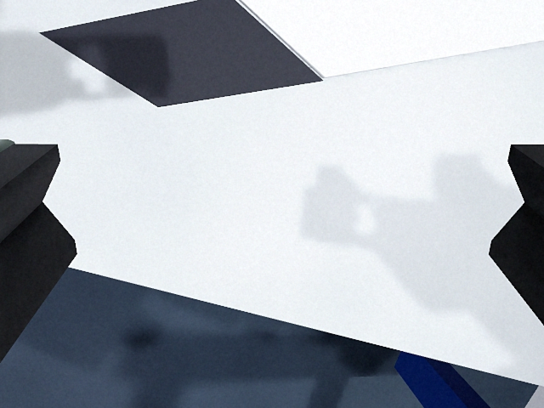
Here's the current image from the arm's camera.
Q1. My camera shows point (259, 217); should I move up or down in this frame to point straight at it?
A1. Nudge it down.

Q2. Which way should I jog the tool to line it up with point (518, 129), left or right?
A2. From what I can see, right.

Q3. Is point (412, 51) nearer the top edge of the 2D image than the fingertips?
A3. Yes.

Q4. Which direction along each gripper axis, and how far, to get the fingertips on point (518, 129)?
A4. You'd move 16.2 cm to the right, 5.7 cm down and 23.4 cm forward.

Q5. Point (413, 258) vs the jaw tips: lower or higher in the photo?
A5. Point (413, 258) is lower in the photo.

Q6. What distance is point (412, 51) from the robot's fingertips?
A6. The fingertips are 23.9 cm from point (412, 51).

